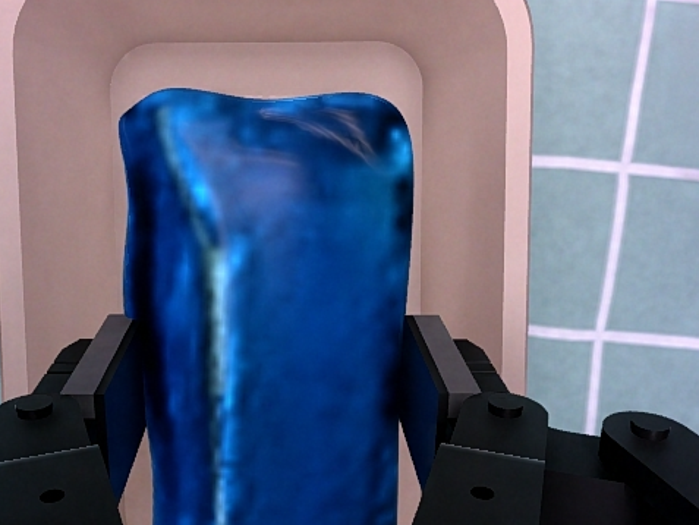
the blue snack packet @ <273, 230> depth (from camera):
14.2 cm.
the point at <534, 151> depth (from camera):
22.5 cm.
the point at <261, 266> depth (from camera):
14.3 cm.
the point at <654, 474> depth (from camera):
10.1 cm.
the point at <245, 189> depth (from camera):
14.1 cm.
the point at <68, 273> depth (from camera):
18.7 cm.
proximity winner the point at <663, 192> vs the point at <75, 452>:
The point at <75, 452>.
the point at <654, 474> to the point at <245, 189> dist:
7.9 cm.
